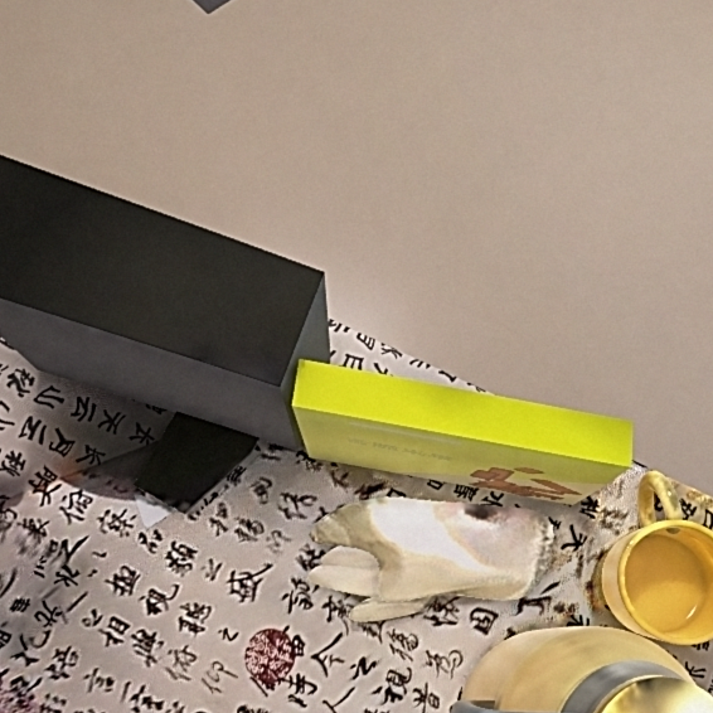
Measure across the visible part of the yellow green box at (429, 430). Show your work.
True size: about 21.6 cm
Edge pixels: (292, 405), (629, 467)
Apparent size = sqrt((629 - 292)^2 + (467 - 405)^2) = 343 px
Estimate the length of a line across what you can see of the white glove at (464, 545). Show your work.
True size: about 18.8 cm
Edge pixels: (311, 569), (552, 532)
Apparent size = sqrt((552 - 311)^2 + (569 - 532)^2) = 244 px
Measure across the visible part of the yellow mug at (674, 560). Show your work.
True size: about 9.9 cm
Edge pixels: (615, 615), (709, 529)
Apparent size = sqrt((709 - 615)^2 + (615 - 529)^2) = 127 px
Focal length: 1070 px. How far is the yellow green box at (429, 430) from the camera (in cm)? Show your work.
Distance from the camera = focal length * true size / apparent size = 1070 * 21.6 / 343 = 67.4 cm
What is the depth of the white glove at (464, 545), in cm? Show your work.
Distance from the camera = focal length * true size / apparent size = 1070 * 18.8 / 244 = 82.4 cm
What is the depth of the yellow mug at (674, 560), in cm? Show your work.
Distance from the camera = focal length * true size / apparent size = 1070 * 9.9 / 127 = 83.4 cm
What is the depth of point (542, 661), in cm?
64.2
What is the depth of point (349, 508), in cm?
81.3
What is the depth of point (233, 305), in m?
0.643
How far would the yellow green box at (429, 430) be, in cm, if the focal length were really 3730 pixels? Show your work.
Distance from the camera = focal length * true size / apparent size = 3730 * 21.6 / 343 = 234.9 cm
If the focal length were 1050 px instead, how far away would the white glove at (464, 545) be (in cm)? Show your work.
Distance from the camera = focal length * true size / apparent size = 1050 * 18.8 / 244 = 80.9 cm
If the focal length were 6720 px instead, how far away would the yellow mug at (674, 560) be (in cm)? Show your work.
Distance from the camera = focal length * true size / apparent size = 6720 * 9.9 / 127 = 523.8 cm
